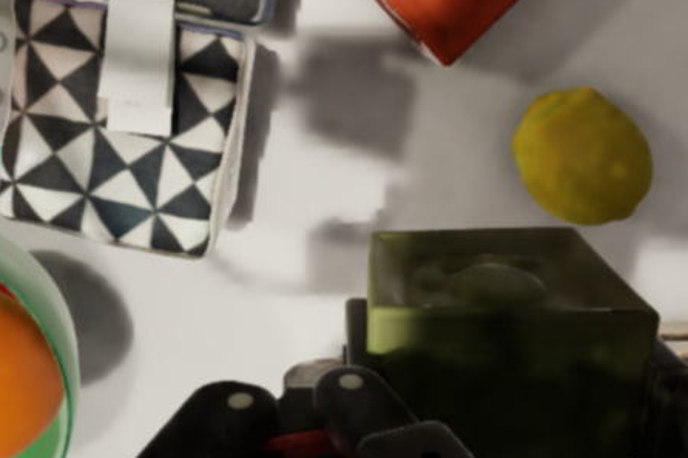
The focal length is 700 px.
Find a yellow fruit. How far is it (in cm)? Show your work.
Position in the image: (588, 131)
Edges: (524, 114), (639, 203)
Span in pixels = sqrt((639 - 524)**2 + (203 - 114)**2) = 145 px
Real span ~ 5.9 cm
Distance from the camera = focal length * real span / span in pixels = 700 * 5.9 / 145 = 28.5 cm
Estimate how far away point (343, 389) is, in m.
0.12
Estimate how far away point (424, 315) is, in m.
0.13
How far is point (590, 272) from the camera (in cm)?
15.4
